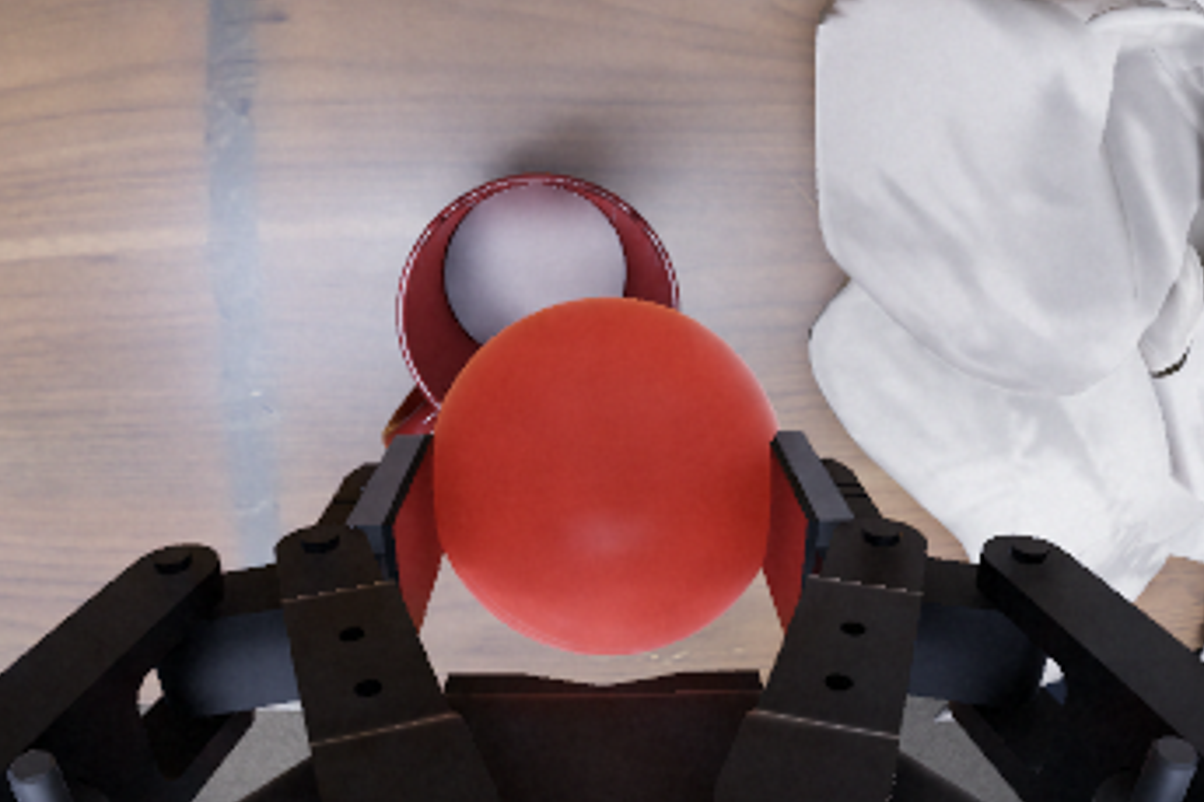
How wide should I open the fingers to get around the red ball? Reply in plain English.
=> The breadth of the red ball is about 52 mm.
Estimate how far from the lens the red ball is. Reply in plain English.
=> In this image, the depth of the red ball is roughly 130 mm.
